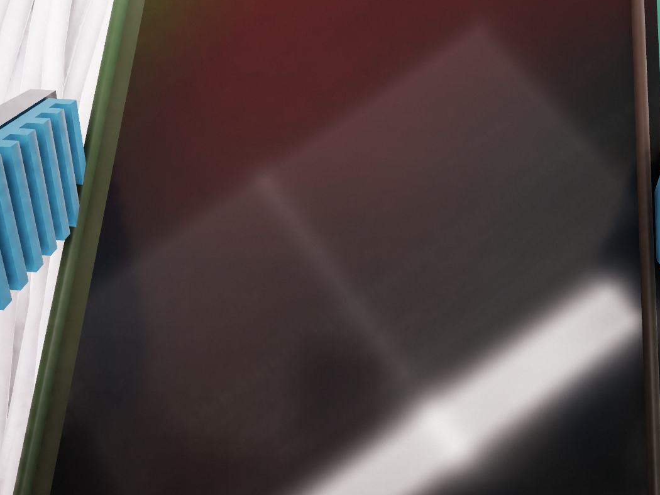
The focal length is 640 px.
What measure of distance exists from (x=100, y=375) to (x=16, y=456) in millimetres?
38

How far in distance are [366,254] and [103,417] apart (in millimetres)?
40

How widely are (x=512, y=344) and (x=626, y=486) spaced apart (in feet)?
0.070

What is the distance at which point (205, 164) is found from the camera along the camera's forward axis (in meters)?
0.088

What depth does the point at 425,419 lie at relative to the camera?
0.081m

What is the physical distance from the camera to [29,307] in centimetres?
11.0

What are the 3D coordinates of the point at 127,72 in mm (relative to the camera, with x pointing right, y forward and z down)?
(-30, 92, -26)

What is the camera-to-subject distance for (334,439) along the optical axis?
8.1 centimetres

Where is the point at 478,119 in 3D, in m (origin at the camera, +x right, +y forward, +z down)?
(0.021, 0.089, -0.018)

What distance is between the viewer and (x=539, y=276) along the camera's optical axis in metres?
0.085

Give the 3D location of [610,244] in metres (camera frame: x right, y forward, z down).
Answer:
(0.037, 0.086, 0.000)

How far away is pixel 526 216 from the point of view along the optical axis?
3.40 inches

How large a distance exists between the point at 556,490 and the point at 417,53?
6.1 cm

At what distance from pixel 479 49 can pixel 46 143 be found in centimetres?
6.0

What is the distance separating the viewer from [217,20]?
3.66 inches

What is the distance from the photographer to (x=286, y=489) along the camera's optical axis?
0.261 feet

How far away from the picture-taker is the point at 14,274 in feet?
0.234

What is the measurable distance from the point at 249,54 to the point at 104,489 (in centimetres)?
6.2
